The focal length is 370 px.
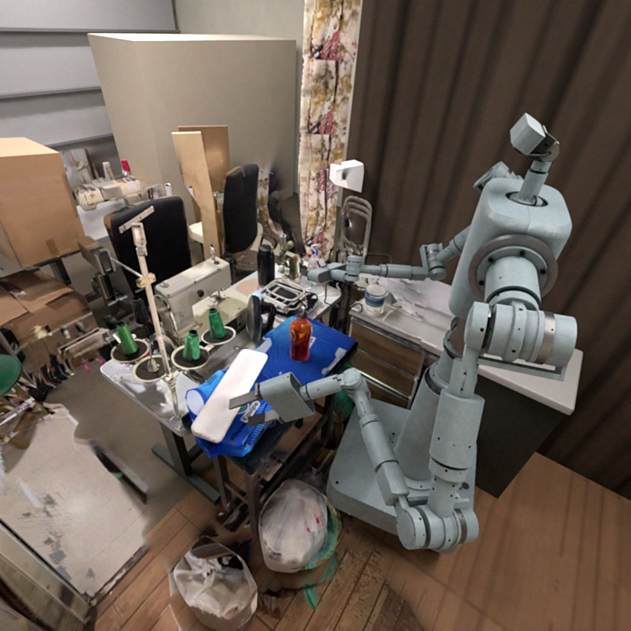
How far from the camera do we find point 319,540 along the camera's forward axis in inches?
57.04

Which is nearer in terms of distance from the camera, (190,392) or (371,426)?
(371,426)

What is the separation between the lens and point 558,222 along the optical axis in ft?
2.475

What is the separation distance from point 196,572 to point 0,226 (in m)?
1.803

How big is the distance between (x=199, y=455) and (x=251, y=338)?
0.707 m

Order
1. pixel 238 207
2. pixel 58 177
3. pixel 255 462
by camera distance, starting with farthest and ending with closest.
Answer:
pixel 238 207 → pixel 58 177 → pixel 255 462

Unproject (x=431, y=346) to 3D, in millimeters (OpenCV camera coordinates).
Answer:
(483, 130, 1547)

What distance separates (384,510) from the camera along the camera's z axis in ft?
4.581

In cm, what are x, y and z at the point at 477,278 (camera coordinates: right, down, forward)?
(34.9, -8.0, 80.1)

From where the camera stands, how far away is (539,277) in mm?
751

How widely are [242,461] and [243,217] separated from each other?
194.4 centimetres

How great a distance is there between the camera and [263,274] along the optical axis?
1.844 m

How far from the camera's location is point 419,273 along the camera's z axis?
1.435m

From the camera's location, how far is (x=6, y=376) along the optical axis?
1.771m

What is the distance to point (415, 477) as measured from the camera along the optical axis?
147.0 centimetres

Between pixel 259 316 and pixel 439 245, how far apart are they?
782 mm

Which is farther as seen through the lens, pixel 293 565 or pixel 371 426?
pixel 293 565
